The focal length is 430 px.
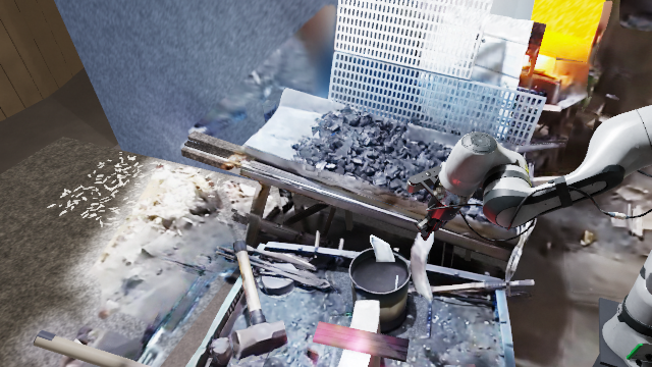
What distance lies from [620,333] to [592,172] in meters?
0.631

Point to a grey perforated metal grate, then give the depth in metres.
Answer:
(496, 114), 1.758 metres

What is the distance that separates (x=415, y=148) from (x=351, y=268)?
24.24 inches

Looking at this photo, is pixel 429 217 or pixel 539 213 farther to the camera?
pixel 429 217

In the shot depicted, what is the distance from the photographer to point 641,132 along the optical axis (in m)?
0.787

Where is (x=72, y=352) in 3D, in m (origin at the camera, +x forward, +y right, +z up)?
(1.165, -0.681, -0.454)

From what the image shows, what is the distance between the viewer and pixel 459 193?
3.176 ft

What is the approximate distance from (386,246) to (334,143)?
18.40 inches

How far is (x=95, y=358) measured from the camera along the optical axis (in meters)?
1.180

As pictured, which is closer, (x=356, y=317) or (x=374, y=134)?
(x=356, y=317)

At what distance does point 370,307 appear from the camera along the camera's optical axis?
126.8 cm

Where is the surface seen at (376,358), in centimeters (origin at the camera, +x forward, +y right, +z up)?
(126.5, 14.7, -51.0)

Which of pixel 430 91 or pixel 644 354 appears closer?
pixel 644 354

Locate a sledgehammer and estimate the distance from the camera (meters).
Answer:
(266, 342), 1.410 meters

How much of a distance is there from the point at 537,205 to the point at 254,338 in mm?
977

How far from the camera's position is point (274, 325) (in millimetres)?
1442

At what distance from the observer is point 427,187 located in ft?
3.458

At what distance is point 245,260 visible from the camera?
5.246 ft

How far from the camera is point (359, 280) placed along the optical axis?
1.466m
